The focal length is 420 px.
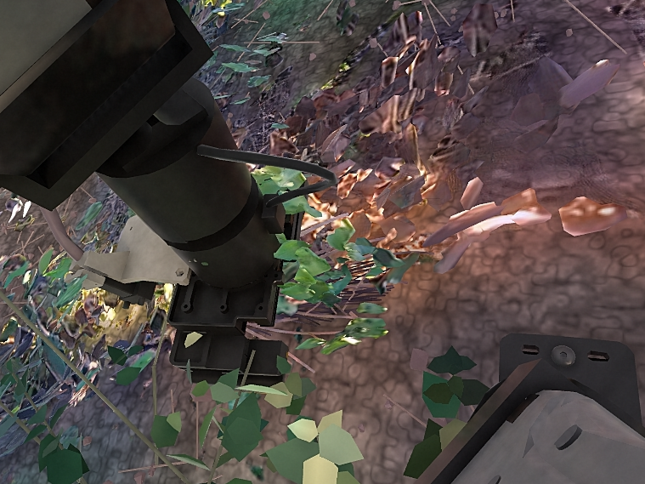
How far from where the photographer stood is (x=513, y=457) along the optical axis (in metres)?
0.083

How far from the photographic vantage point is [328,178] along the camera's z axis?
16.4 cm

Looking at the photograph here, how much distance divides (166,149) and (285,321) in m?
0.215

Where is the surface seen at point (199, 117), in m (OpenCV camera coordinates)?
(-0.048, -0.048, 0.162)

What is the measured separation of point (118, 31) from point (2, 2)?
0.035 m

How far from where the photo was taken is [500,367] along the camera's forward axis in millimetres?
255

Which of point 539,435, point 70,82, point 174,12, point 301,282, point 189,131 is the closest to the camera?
point 539,435

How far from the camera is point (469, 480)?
0.330ft

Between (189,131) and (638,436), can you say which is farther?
(189,131)

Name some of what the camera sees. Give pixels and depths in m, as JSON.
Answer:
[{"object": "leafy plant", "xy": [306, 277], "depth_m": 0.239}]

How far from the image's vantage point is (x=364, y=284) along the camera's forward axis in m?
0.335

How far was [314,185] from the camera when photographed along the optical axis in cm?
19.4

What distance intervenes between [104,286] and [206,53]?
17.6 cm

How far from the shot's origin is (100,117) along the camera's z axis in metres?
0.145

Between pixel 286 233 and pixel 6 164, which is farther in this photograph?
pixel 286 233

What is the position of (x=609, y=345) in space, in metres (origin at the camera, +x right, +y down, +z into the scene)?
(0.164, 0.059, 0.238)

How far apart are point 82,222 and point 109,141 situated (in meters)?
0.122

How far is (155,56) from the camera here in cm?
14.8
